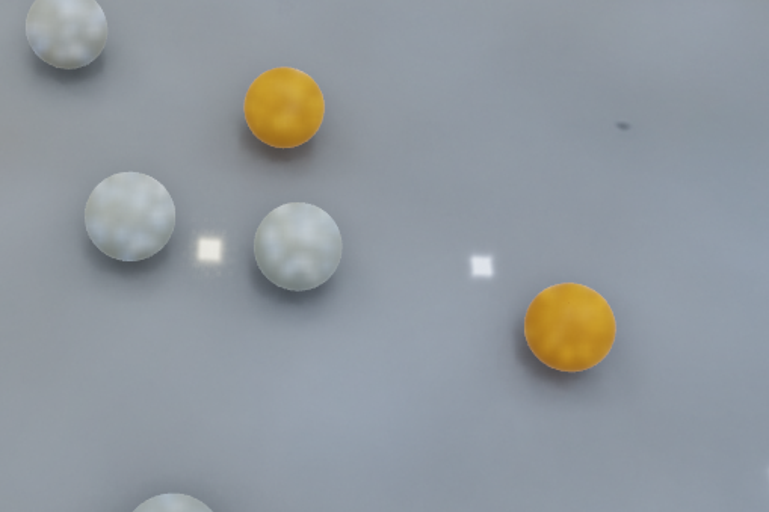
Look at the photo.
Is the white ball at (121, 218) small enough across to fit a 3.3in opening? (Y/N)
Y.
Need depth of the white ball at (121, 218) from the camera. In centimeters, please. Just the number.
41.7
